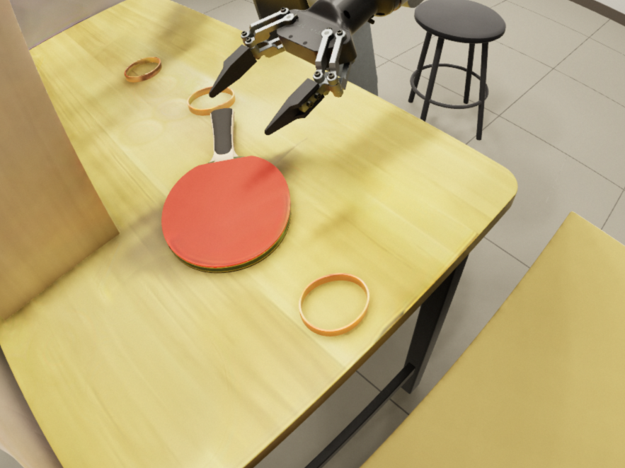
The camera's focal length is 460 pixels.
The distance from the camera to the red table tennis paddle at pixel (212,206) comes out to 52.0 cm.
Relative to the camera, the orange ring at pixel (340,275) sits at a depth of 45.9 cm.
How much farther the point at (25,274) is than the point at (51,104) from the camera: 7.8 cm.
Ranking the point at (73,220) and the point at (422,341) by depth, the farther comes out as the point at (422,341).
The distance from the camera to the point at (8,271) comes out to 42.6 cm.
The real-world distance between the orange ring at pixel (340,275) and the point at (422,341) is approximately 48.0 cm.
